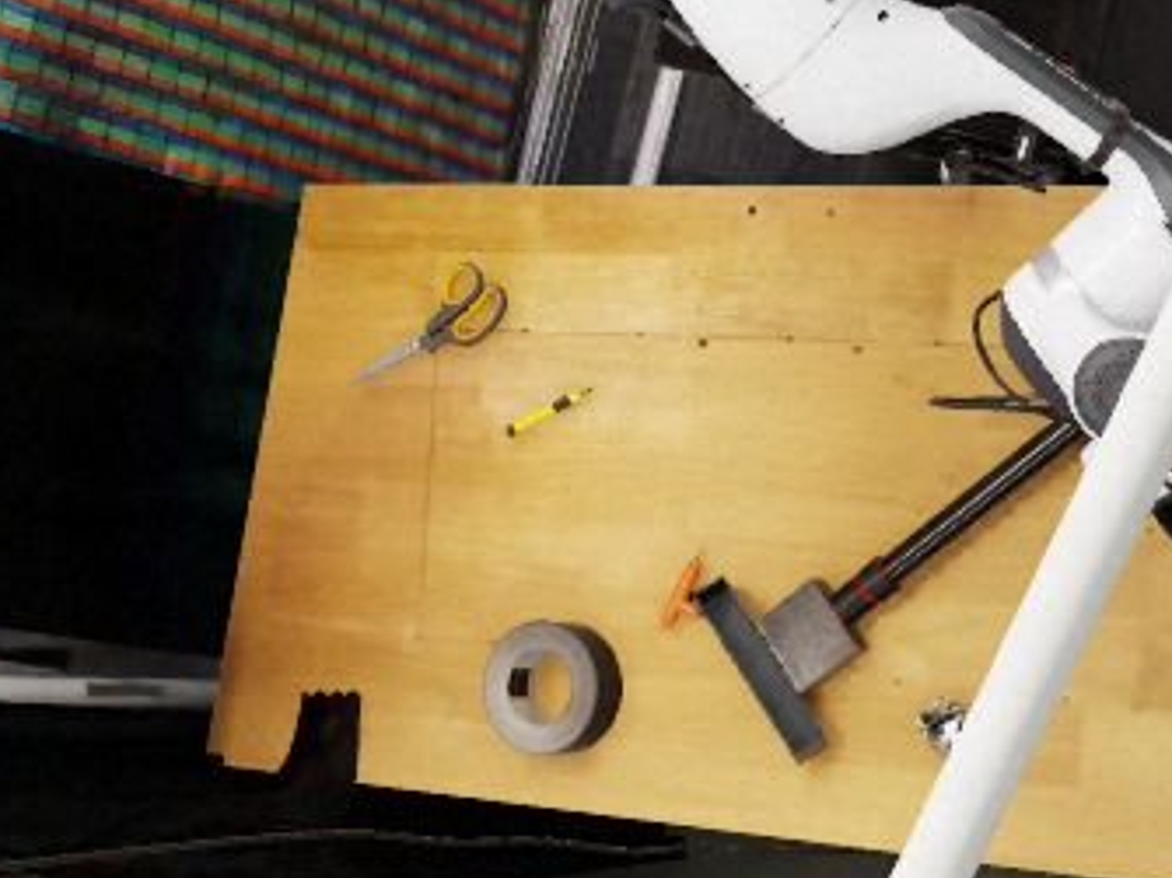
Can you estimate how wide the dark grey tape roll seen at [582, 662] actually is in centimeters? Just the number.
13
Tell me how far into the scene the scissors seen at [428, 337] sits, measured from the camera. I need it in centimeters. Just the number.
231
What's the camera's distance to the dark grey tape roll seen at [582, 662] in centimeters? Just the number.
217
